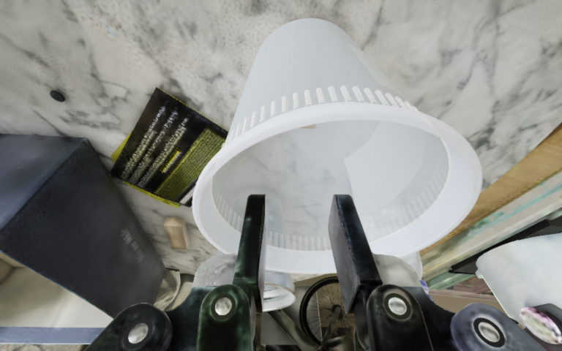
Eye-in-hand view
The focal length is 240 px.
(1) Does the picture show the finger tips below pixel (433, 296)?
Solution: no
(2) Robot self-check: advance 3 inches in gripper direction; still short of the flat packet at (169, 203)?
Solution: yes
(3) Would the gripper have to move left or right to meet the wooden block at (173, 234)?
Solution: left
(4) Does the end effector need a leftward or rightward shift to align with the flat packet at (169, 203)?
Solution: left
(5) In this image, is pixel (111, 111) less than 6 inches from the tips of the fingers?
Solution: no
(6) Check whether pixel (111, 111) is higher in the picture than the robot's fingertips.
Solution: yes
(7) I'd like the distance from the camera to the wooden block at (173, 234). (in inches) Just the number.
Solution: 14.1
